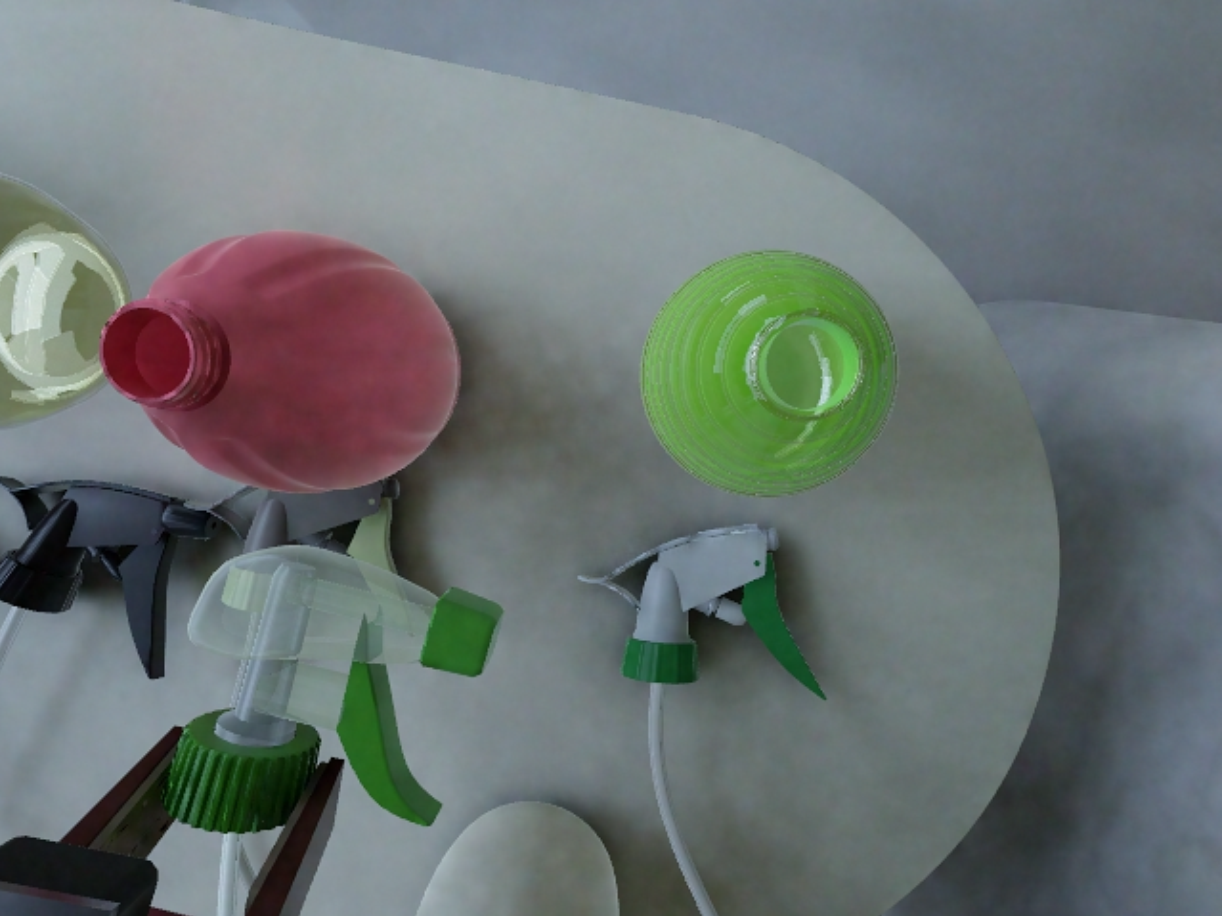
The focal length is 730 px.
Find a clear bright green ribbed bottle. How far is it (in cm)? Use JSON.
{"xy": [798, 335], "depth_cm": 29.7}
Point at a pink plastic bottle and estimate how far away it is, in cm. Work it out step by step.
Pixel: (322, 404)
Edge pixels: (184, 256), (403, 467)
Apparent span = √((403 − 184)² + (467 − 256)²) = 304 px
Real span ≈ 9.1 cm
Depth = focal length × real span ÷ apparent span = 730 × 9.1 ÷ 304 = 21.9 cm
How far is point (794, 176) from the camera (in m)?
0.292
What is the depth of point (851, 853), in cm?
32.1
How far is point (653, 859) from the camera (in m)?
0.326
